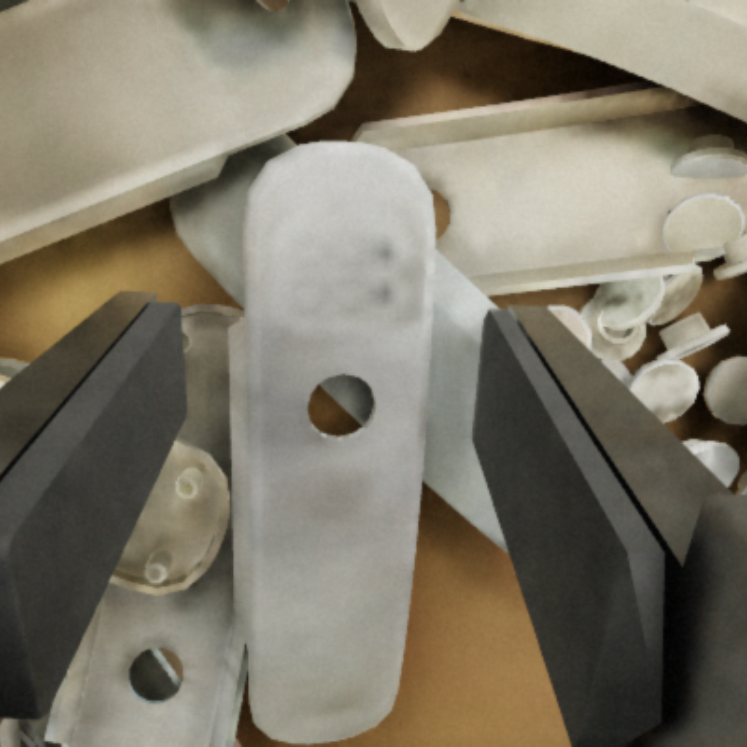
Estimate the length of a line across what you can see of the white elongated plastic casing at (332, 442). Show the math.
Actual size ≈ 2.6 cm
Edge pixels: (231, 437), (423, 447)
Apparent size = √((423 − 231)² + (447 − 437)²) = 192 px
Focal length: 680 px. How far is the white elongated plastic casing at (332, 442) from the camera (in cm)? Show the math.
Depth = focal length × actual size / apparent size = 680 × 2.6 / 192 = 9.2 cm
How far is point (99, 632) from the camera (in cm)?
11.1
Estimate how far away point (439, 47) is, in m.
0.110
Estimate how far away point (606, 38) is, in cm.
8.5
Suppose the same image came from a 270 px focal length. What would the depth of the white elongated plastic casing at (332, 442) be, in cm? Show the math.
Depth = focal length × actual size / apparent size = 270 × 2.6 / 192 = 3.7 cm
